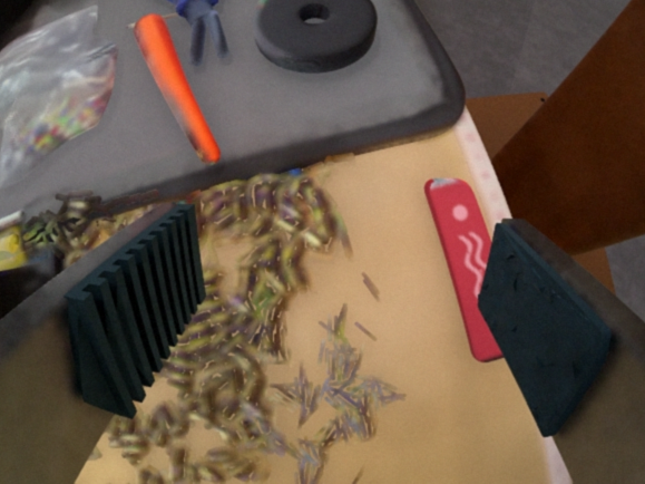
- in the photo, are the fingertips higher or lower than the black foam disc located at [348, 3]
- In the photo, the fingertips appear lower than the black foam disc located at [348, 3].
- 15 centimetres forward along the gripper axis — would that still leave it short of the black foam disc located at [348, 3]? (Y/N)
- N
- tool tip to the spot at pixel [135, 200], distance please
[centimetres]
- roughly 11.0 centimetres
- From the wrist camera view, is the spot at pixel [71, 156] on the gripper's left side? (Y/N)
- Y
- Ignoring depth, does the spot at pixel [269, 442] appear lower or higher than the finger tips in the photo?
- The spot at pixel [269, 442] is lower in the photo.
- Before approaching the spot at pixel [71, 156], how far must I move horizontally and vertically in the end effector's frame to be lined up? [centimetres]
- The gripper should go 14.1 centimetres left and 1.5 centimetres up.
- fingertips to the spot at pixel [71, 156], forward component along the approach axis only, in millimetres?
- It's 75 millimetres.
